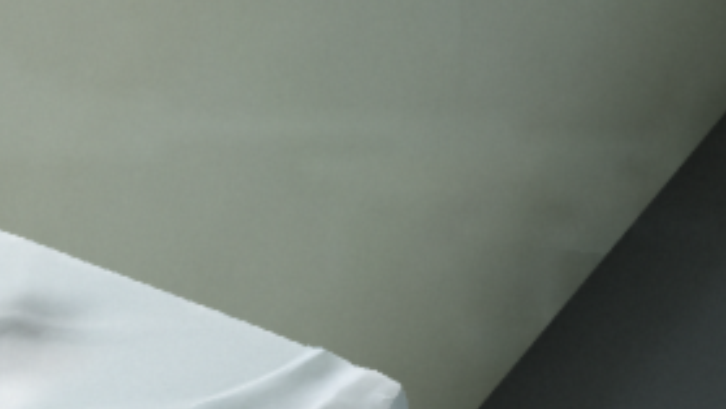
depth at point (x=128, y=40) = 4.07 m
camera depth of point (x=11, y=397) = 2.77 m
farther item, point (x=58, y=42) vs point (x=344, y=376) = Point (x=58, y=42)
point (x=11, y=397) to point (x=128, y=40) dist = 1.33 m
